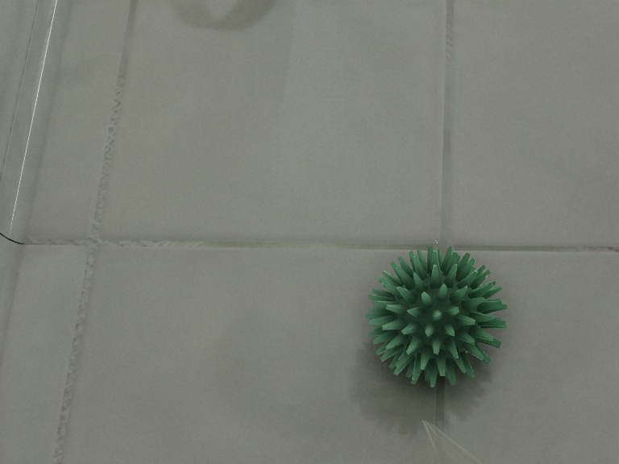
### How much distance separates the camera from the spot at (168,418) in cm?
Close to 58.4 centimeters.

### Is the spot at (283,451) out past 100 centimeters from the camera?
No.

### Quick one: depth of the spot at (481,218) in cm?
The camera is 62.5 centimeters from the spot at (481,218).

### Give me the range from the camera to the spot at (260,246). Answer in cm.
About 62.4 centimeters.

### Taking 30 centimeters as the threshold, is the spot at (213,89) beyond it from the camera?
Yes.

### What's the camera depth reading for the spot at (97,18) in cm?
Roughly 69.2 centimeters.

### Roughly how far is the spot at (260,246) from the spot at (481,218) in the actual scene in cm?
It's about 7.0 centimeters.

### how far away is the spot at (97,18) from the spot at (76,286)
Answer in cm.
They're about 11.8 centimeters apart.

